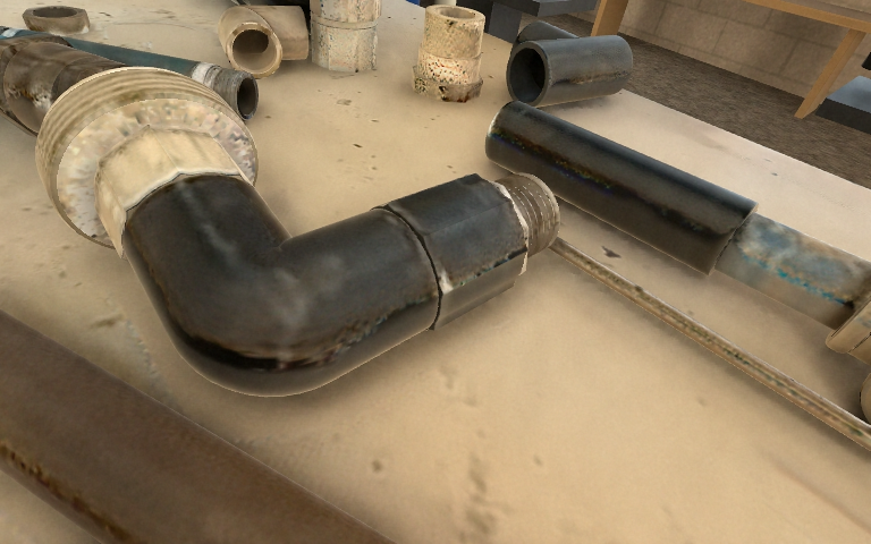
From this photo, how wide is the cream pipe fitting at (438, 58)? roughly 3.4 cm
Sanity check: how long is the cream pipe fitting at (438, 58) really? roughly 5.1 cm
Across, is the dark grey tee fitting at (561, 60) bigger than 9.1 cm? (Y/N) N
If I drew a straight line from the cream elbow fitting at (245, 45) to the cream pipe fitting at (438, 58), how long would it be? roughly 11.4 cm
